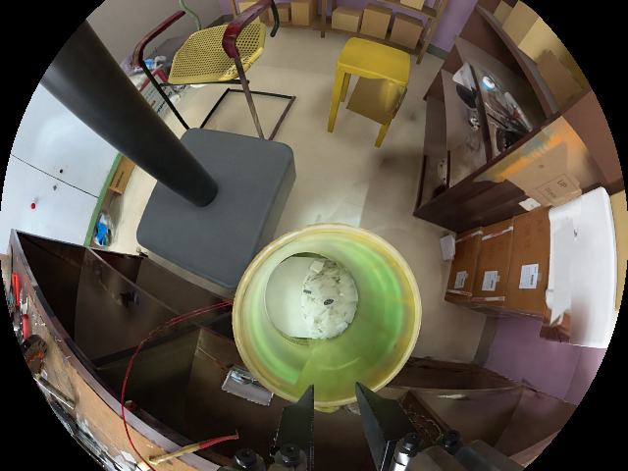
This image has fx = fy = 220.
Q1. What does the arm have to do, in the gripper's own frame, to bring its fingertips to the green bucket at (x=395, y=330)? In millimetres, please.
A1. right 128 mm / down 40 mm / forward 231 mm

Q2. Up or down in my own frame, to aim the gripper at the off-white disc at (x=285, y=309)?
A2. down

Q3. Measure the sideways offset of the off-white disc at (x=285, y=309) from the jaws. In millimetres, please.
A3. left 87 mm

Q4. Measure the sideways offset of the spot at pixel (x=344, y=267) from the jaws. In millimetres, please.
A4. right 67 mm

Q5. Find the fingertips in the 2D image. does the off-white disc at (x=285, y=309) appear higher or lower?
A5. higher

